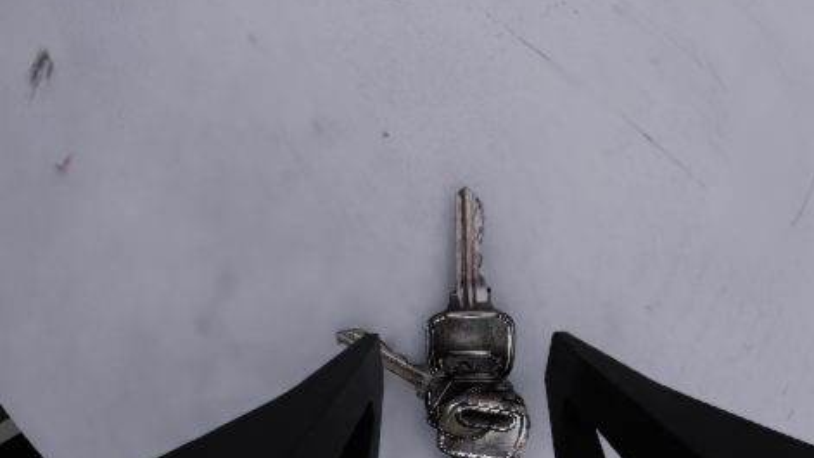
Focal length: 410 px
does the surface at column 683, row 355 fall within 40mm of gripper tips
No.
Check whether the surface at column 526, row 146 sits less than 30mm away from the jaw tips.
No.
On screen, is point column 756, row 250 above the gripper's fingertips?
Yes.
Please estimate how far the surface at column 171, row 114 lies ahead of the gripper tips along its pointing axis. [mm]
Roughly 44mm.
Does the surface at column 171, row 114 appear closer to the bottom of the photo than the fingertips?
No.
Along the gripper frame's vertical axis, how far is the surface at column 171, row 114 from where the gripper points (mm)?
Approximately 53mm up.
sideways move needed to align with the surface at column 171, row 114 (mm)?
For the surface at column 171, row 114: 91mm to the left.
